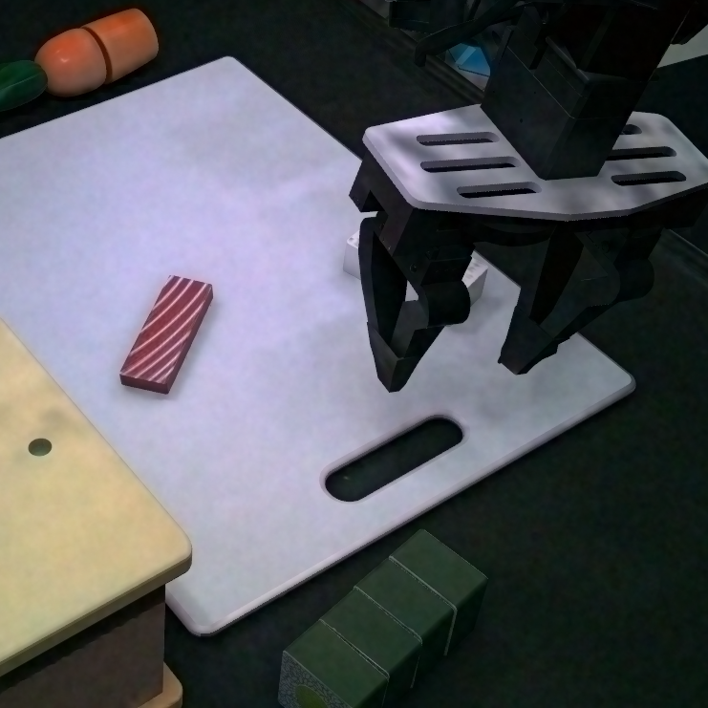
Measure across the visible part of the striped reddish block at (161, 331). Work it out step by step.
Physical size ≈ 2.7 cm
Edges: (144, 323), (190, 346)
Apparent size = √((190 - 144)² + (346 - 323)²) = 51 px
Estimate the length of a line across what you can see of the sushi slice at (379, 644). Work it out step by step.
Physical size ≈ 4.6 cm
Edges: (345, 596), (409, 686)
Apparent size = √((409 - 345)² + (686 - 596)²) = 110 px
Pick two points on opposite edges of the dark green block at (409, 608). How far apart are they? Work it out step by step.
Physical size ≈ 5.0 cm
Edges: (382, 561), (439, 662)
Apparent size = √((439 - 382)² + (662 - 561)²) = 116 px
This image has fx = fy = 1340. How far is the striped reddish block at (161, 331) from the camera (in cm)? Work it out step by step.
Depth = focal length × physical size / apparent size = 1340 × 2.7 / 51 = 70.9 cm
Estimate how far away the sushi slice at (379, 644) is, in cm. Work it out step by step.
Depth = focal length × physical size / apparent size = 1340 × 4.6 / 110 = 56.0 cm
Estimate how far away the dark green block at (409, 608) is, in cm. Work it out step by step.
Depth = focal length × physical size / apparent size = 1340 × 5.0 / 116 = 57.8 cm
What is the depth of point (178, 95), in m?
0.854
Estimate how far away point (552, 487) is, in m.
0.645
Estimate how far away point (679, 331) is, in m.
0.729
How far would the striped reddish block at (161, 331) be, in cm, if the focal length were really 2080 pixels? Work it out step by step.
Depth = focal length × physical size / apparent size = 2080 × 2.7 / 51 = 110.1 cm
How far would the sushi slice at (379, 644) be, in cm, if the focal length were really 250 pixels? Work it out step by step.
Depth = focal length × physical size / apparent size = 250 × 4.6 / 110 = 10.5 cm
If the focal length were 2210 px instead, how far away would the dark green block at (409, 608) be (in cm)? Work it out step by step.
Depth = focal length × physical size / apparent size = 2210 × 5.0 / 116 = 95.3 cm
